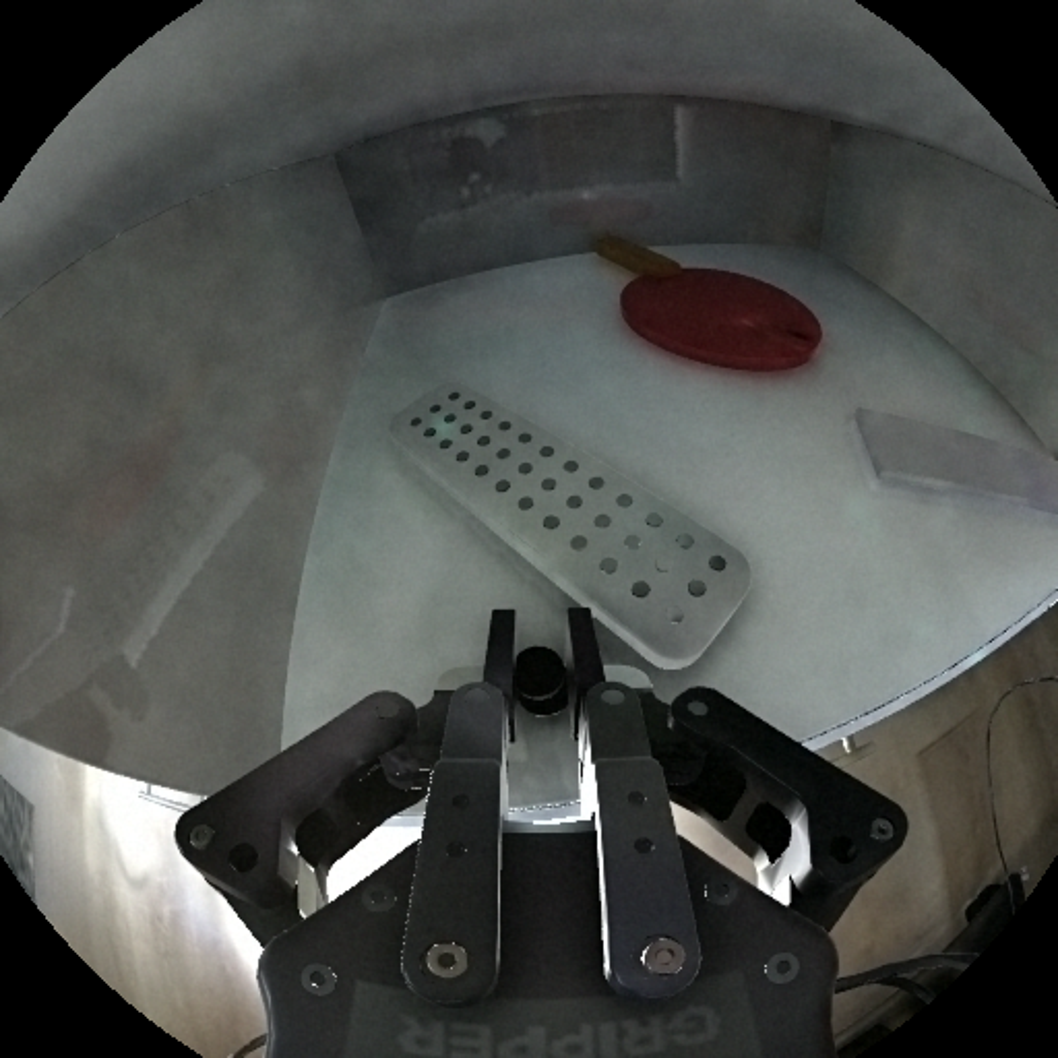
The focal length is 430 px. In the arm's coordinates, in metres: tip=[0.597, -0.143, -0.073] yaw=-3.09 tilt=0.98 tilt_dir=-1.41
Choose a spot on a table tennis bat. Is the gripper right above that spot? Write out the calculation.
Table tennis bat: pixel (701, 302)
Where the gripper would land: (547, 655)
Error right in the picture ≈ 0.120 m
Error up in the picture ≈ 0.234 m
Picture right, in the arm's axes = (cos(yaw), sin(yaw)) = (cos(-3.09), sin(-3.09)) = (-0.999, -0.052)
Picture up, in the arm's axes = (-sin(yaw), cos(yaw)) = (0.052, -0.999)
Move = error right * picture right + error up * picture up = 0.120 * (-0.999, -0.052) + 0.234 * (0.052, -0.999) = (-0.108, -0.240) m
Goal = tip + move = (0.597, -0.143) + (-0.108, -0.240) = (0.489, -0.383) m
Distance to move = sqrt((-0.108)^2 + (-0.240)^2) = 0.263 m
Lined up (within 0.02 m)? 0.263 >= 0.02, so no
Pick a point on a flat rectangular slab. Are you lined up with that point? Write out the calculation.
Flat rectangular slab: pixel (885, 432)
Where the gripper would land: (547, 655)
Error right in the picture ≈ 0.187 m
Error up in the picture ≈ 0.090 m
Picture right, in the arm's axes = (cos(yaw), sin(yaw)) = (cos(-3.09), sin(-3.09)) = (-0.999, -0.052)
Picture up, in the arm's axes = (-sin(yaw), cos(yaw)) = (0.052, -0.999)
Move = error right * picture right + error up * picture up = 0.187 * (-0.999, -0.052) + 0.090 * (0.052, -0.999) = (-0.182, -0.100) m
Goal = tip + move = (0.597, -0.143) + (-0.182, -0.100) = (0.415, -0.243) m
Distance to move = sqrt((-0.182)^2 + (-0.100)^2) = 0.208 m
Lined up (within 0.02 m)? 0.208 >= 0.02, so no
